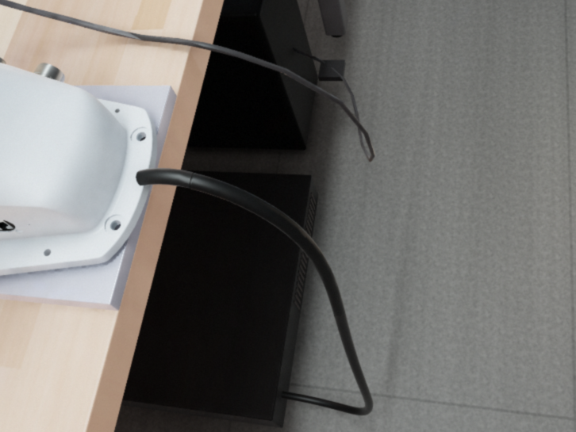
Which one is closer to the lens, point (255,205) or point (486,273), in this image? Point (255,205).
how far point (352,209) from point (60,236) 0.92 metres.
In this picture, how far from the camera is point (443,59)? 1.49 metres.
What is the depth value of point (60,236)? 0.51 metres.
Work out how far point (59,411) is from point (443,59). 1.24 metres.
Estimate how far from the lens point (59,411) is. 0.48 metres.
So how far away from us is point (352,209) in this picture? 1.37 metres.
